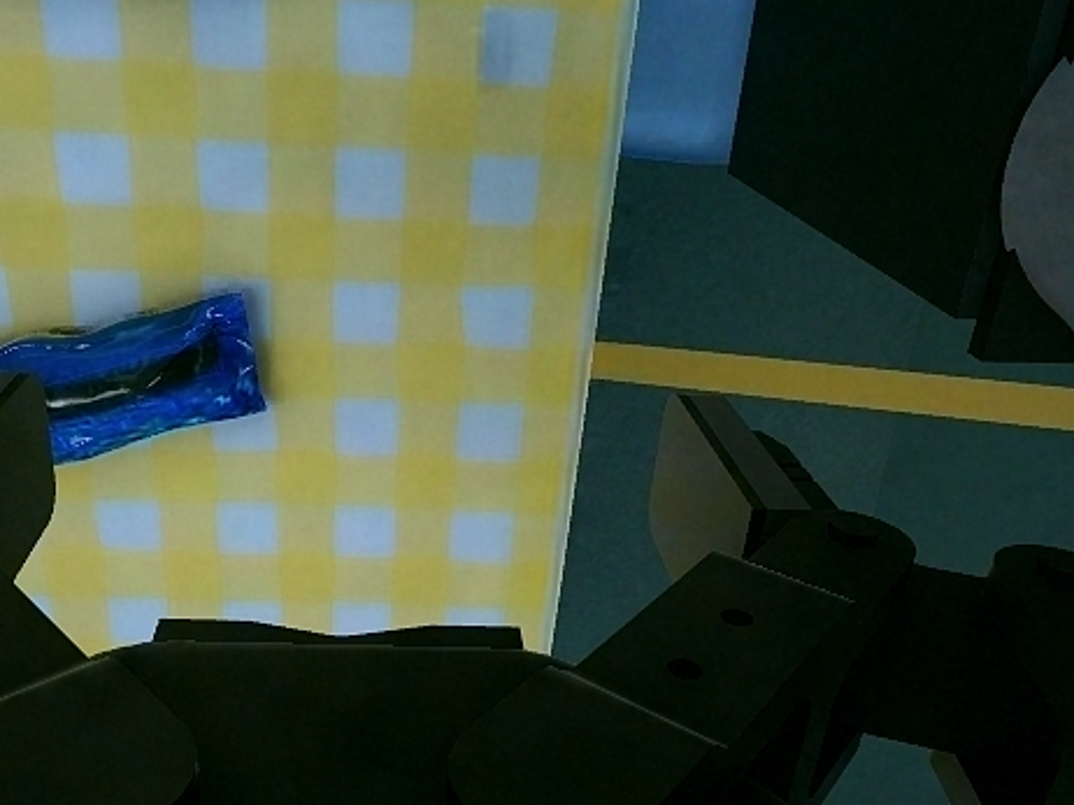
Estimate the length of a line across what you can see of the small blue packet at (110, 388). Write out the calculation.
Real size: about 4.9 cm
Edges: (97, 330), (123, 446)
Apparent size = sqrt((123 - 97)^2 + (446 - 330)^2) = 119 px
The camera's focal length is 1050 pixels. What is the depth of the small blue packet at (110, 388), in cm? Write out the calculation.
Distance from the camera = focal length * real size / apparent size = 1050 * 4.9 / 119 = 43.2 cm
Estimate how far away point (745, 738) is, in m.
0.070
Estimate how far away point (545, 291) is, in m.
0.447
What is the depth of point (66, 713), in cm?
6.4
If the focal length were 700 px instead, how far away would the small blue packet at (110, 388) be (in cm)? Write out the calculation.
Distance from the camera = focal length * real size / apparent size = 700 * 4.9 / 119 = 28.8 cm
